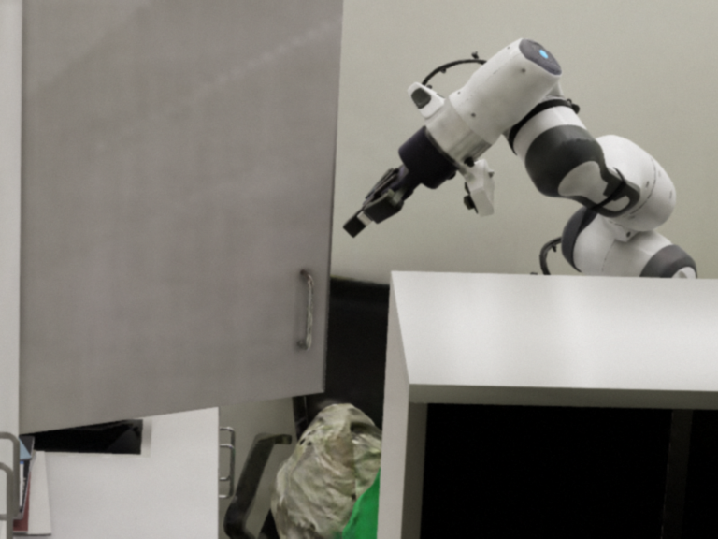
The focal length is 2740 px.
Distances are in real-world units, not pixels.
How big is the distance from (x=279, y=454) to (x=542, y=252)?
1.518 metres

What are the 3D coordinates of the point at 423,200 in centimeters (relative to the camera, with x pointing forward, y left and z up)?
(534.3, -12.5, 13.4)

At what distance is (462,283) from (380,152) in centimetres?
251.3

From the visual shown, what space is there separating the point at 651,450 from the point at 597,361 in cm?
10.2

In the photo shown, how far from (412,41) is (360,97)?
148 millimetres

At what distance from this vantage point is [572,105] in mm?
3660

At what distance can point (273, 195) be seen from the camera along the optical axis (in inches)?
141.34

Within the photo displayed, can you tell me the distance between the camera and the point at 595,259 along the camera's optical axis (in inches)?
156.23

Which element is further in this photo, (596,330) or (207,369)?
(207,369)

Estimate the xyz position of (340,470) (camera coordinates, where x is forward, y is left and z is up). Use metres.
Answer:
(4.996, 0.033, -0.365)

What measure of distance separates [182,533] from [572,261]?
0.828m

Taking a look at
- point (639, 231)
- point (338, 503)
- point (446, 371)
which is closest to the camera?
point (446, 371)

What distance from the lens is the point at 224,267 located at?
11.789 feet

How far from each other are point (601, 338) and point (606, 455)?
0.145 meters

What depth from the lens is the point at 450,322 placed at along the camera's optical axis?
2697 mm

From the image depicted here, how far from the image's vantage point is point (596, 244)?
3967 mm

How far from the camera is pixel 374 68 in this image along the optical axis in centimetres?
524.8

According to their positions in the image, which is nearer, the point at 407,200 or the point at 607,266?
the point at 607,266

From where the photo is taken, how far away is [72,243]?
3.483m

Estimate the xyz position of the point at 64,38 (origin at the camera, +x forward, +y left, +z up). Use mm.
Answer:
(3386, 363, 285)

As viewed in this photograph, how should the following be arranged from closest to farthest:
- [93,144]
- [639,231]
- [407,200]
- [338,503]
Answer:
[93,144] < [639,231] < [338,503] < [407,200]

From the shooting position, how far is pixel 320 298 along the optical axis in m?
3.675
